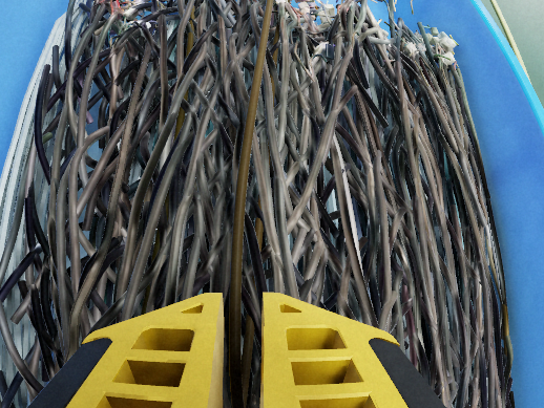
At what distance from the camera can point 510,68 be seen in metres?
0.17

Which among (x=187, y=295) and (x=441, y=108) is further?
(x=441, y=108)

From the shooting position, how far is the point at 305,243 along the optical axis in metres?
0.14

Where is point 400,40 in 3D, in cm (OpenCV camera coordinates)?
(8.5, -10.7, 21.6)

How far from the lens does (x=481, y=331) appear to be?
15.5cm

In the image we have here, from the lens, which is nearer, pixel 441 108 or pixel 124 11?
pixel 124 11

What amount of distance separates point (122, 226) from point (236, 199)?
0.06 m

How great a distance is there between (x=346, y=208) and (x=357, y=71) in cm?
8.0

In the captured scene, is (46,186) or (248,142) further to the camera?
(46,186)

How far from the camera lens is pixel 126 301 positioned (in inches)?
4.06

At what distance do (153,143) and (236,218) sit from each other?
0.240ft

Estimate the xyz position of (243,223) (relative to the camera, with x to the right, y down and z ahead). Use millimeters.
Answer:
(-8, 6, 103)

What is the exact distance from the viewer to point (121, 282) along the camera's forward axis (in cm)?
10.9

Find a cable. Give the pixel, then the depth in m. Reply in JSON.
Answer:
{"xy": [239, 402], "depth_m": 0.084}

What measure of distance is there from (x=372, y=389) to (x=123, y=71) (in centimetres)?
16.7

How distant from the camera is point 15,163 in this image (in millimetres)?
130

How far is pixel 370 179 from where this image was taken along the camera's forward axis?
0.16 metres

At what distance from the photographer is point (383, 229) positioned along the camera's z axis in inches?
5.68
